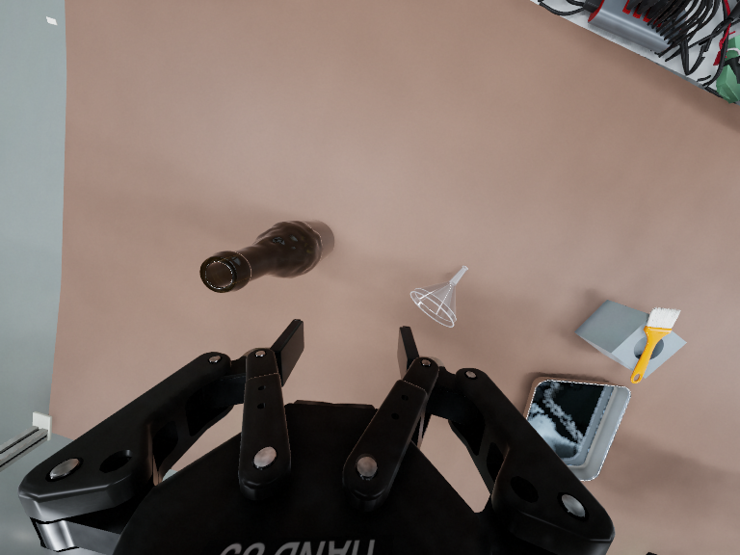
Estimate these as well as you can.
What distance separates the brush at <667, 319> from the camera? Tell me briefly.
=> The brush at <667, 319> lies at roughly 0.40 metres from the camera.
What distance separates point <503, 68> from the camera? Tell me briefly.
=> Point <503, 68> lies at roughly 0.39 metres from the camera.
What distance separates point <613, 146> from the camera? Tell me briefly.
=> Point <613, 146> lies at roughly 0.41 metres from the camera.
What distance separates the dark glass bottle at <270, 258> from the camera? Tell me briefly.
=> The dark glass bottle at <270, 258> lies at roughly 0.23 metres from the camera.
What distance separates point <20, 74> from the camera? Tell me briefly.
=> Point <20, 74> lies at roughly 1.03 metres from the camera.
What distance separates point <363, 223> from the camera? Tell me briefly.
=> Point <363, 223> lies at roughly 0.45 metres from the camera.
